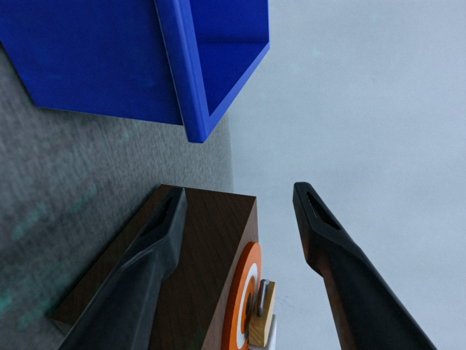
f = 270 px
is the gripper right of pixel [80, 106]
A. Yes
B. No
Answer: A
How far is pixel [47, 130] from the end effector fingertips?
A. 1.7 inches
B. 2.9 inches
Answer: B
how far pixel [250, 236] from gripper fingers
A. 2.2 inches
B. 1.1 inches
Answer: A
How far to go forward till I'm level with pixel [80, 106] in inches?
Answer: 0.2 inches
